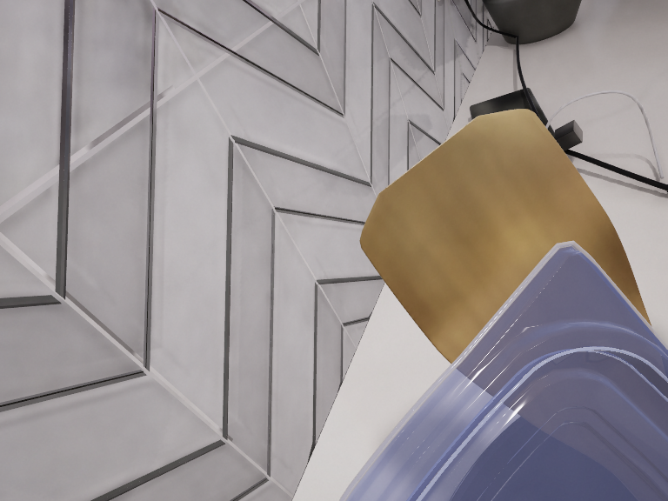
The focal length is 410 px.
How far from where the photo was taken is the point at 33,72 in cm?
18.8

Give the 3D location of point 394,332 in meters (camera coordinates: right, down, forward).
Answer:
(0.063, 0.086, 0.431)

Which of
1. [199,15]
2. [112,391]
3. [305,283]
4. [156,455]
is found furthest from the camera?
[305,283]

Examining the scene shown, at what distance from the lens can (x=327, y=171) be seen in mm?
390

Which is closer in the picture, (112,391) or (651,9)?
(112,391)

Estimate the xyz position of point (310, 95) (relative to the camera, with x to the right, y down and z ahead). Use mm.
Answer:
(-21, -138, 367)

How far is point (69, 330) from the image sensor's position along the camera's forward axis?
20.0 centimetres

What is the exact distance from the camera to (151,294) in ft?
0.776

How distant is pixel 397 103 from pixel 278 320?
341mm

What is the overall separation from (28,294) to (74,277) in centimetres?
2.1

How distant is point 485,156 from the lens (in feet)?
0.344

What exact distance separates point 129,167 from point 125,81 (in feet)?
0.153

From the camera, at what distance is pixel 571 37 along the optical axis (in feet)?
2.621

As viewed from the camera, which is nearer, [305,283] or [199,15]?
[199,15]

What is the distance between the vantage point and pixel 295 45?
350 millimetres

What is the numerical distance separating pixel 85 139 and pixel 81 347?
0.341 ft

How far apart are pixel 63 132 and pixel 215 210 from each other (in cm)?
9.8

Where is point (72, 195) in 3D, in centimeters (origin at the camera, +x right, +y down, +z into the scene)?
(-12.8, -2.7, 20.2)

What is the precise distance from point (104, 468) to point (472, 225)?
8.79 inches

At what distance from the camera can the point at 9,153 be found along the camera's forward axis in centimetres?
18.0

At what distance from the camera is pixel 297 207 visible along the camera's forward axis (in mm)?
352

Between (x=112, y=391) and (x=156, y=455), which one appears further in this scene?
(x=156, y=455)

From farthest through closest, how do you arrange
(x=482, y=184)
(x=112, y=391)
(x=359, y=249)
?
(x=359, y=249) → (x=112, y=391) → (x=482, y=184)
